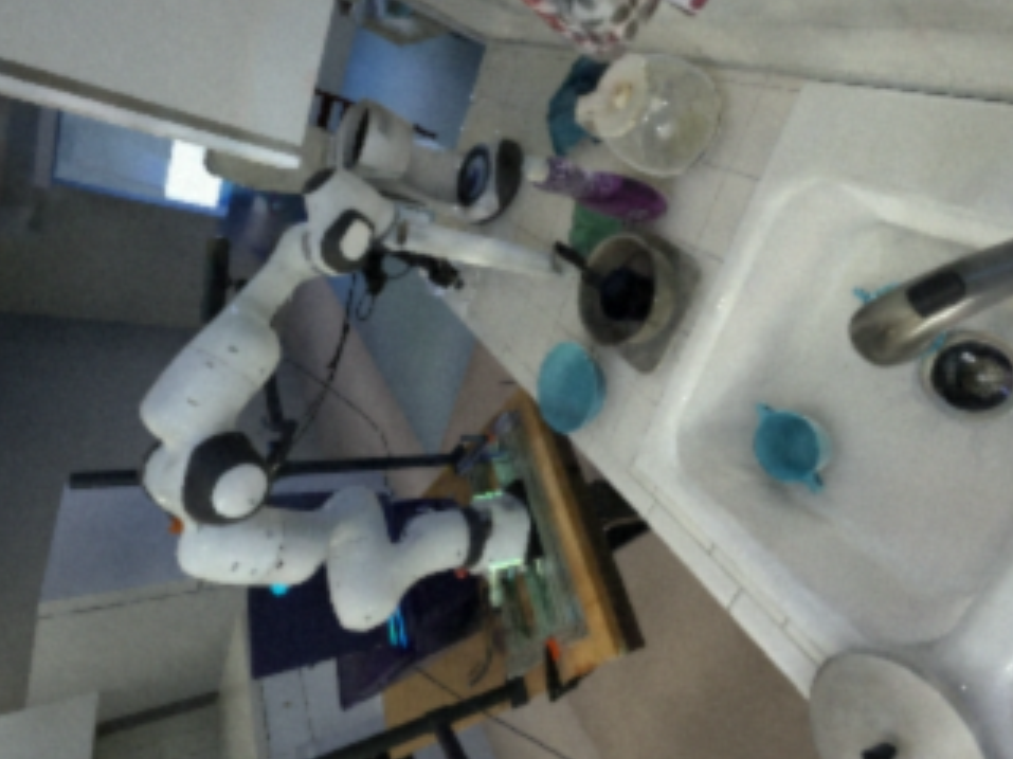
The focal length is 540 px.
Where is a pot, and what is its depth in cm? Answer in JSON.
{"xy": [589, 306], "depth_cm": 83.1}
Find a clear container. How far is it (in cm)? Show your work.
Position in the image: (658, 103)
Endpoints: (616, 153), (700, 69)
Apparent size = sqrt((700 - 616)**2 + (153 - 69)**2) = 119 px
Real size ~ 14.7 cm
Distance from the camera = focal length * real size / apparent size = 540 * 14.7 / 119 = 66.7 cm
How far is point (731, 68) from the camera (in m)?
0.74
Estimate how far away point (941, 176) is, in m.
0.53
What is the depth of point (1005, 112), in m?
0.49
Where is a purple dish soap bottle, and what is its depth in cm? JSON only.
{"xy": [554, 169], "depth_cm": 67.0}
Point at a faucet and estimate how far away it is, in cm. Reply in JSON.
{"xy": [906, 309], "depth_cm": 35.2}
